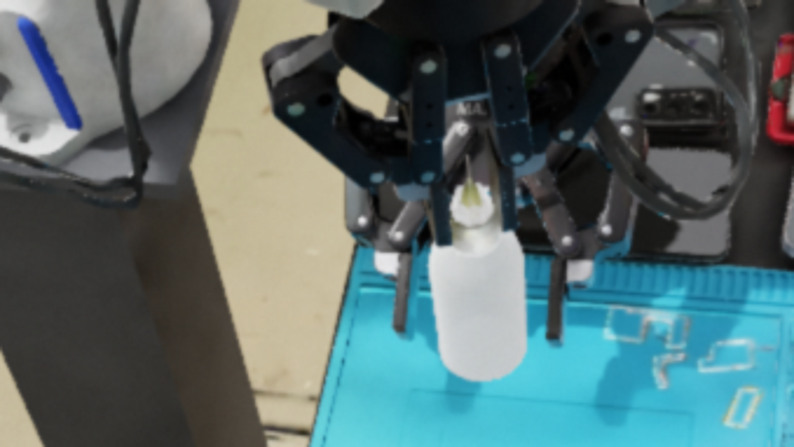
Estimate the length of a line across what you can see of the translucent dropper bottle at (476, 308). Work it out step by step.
True size ~ 3.5 cm
Edge pixels: (435, 314), (524, 302)
Size in the image = sqrt((524 - 435)**2 + (314 - 302)**2) = 90 px
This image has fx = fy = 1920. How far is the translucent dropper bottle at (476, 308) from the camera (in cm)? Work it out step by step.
Depth = focal length * true size / size in the image = 1920 * 3.5 / 90 = 74.7 cm
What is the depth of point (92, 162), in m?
1.019
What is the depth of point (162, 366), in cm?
122.4
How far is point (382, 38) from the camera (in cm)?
63.2
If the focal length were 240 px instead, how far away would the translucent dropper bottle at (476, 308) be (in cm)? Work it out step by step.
Depth = focal length * true size / size in the image = 240 * 3.5 / 90 = 9.3 cm
